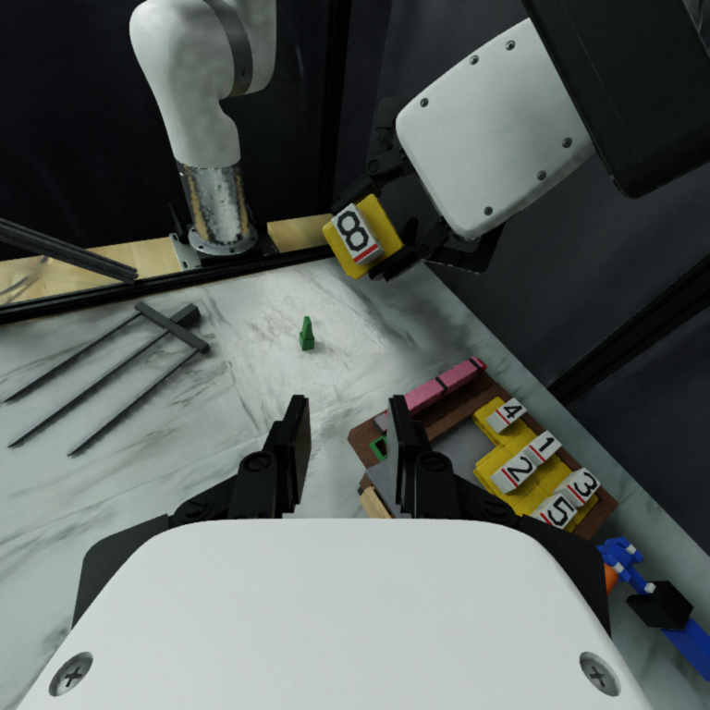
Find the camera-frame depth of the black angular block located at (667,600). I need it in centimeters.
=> 23.7 cm
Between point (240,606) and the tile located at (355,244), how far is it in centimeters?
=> 21.5 cm
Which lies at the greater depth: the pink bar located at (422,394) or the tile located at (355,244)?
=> the pink bar
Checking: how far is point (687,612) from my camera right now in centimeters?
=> 23.4 cm
